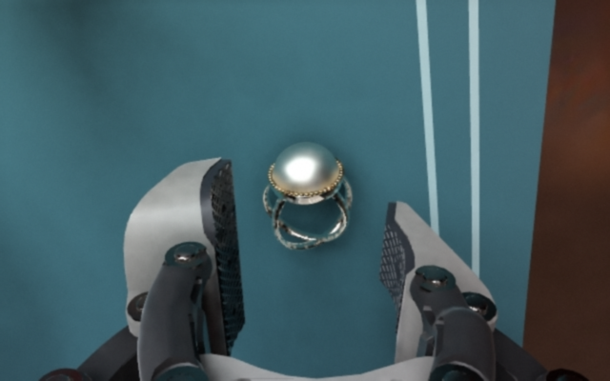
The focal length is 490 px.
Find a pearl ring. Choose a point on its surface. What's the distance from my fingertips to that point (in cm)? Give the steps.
Where the fingertips would meet: at (310, 214), depth ≈ 16.0 cm
Pearl ring: at (299, 176), depth ≈ 15.2 cm
Forward = object depth - fingertip depth = 15.2 - 16.0 = -0.8 cm
Right of the fingertips ≈ -0.3 cm
Down from the fingertips ≈ -1.2 cm
Straight-line distance = √(forward² + right² + down²) = √((-0.8)² + (-0.3)² + (-1.2)²) = 1.5 cm
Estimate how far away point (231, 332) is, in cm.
14.5
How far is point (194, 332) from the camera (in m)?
0.09
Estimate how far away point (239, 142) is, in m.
0.17
